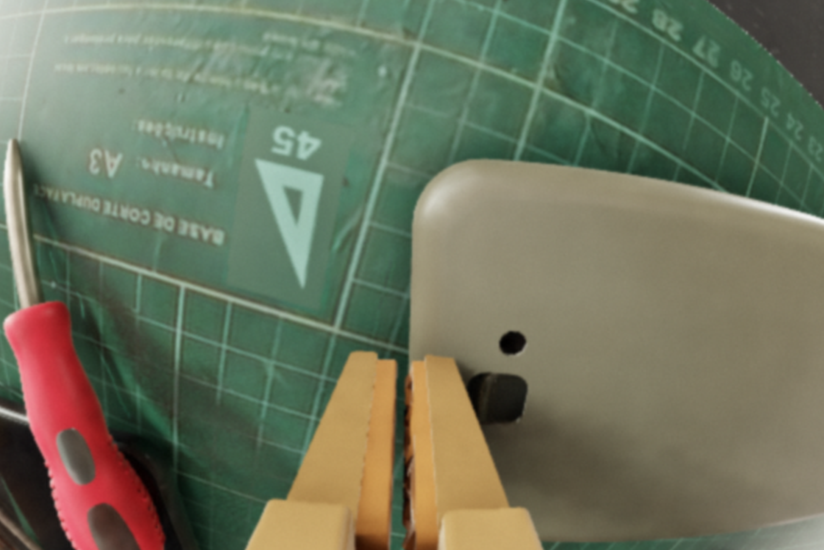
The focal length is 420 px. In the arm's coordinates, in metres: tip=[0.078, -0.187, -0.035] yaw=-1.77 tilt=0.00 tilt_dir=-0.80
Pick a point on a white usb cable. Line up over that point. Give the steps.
White usb cable: at (10, 521)
Where the gripper would land: (400, 364)
Gap right in the picture ≈ -0.165 m
Gap up in the picture ≈ -0.087 m
Picture right, in the arm's axes = (cos(yaw), sin(yaw)) = (cos(-1.77), sin(-1.77)) = (-0.198, -0.980)
Picture up, in the arm's axes = (-sin(yaw), cos(yaw)) = (0.980, -0.198)
Move = gap right · picture right + gap up · picture up = -0.165 · (-0.198, -0.980) + (-0.087) · (0.980, -0.198) = (-0.053, 0.179) m
New position = tip + move = (0.078, -0.187) + (-0.053, 0.179) = (0.025, -0.008) m
Length of the move = √((-0.053)² + 0.179²) = 0.187 m
Lined up already (within 0.02 m)? 0.187 ≥ 0.02, so no
